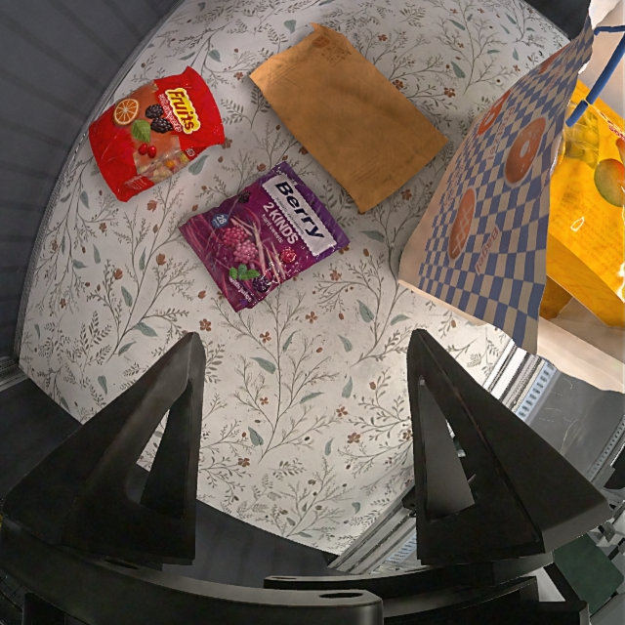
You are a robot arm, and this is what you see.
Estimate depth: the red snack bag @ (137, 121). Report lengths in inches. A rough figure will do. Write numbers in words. Eleven inches
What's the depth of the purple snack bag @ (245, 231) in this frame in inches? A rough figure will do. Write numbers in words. Thirteen inches
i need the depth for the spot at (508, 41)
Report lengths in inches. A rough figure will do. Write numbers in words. Twelve inches
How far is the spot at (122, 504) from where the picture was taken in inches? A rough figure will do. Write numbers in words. Two inches
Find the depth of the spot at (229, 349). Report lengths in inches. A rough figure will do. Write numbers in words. Fifteen inches
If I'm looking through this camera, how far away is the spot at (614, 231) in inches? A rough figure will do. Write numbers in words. Four inches
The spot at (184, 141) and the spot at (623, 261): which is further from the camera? The spot at (184, 141)
